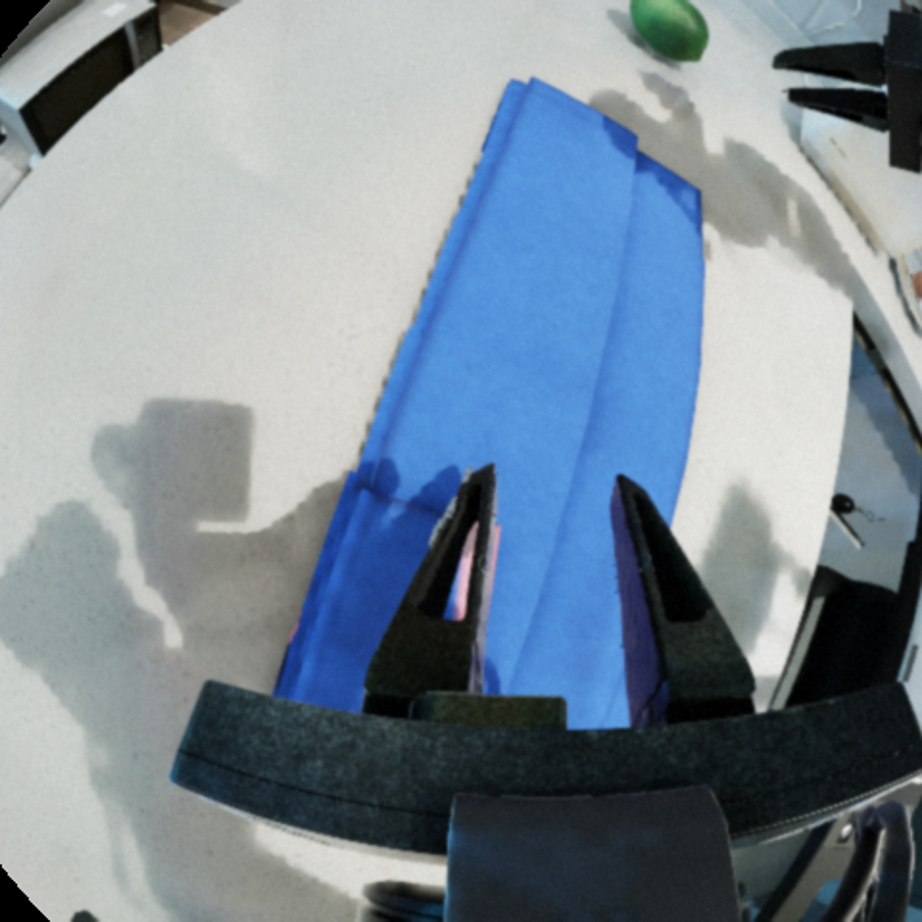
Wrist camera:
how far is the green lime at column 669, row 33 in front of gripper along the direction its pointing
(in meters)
0.342m

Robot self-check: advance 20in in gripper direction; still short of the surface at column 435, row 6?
no

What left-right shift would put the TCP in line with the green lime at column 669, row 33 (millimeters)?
right 112mm

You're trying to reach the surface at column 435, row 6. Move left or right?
left

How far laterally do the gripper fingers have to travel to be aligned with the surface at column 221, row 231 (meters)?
left 0.145m

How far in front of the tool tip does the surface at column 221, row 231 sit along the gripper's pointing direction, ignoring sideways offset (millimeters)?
86mm

